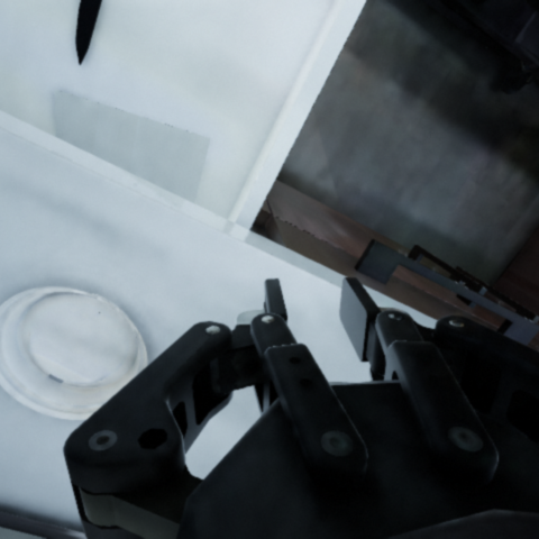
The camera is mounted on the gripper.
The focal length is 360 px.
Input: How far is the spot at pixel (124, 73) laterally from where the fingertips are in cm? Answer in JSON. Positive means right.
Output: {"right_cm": -13.1}
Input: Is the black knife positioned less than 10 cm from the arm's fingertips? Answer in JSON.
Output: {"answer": false}
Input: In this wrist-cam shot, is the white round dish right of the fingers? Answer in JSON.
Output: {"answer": false}
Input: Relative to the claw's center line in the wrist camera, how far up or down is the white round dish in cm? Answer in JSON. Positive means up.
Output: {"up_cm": -6.1}
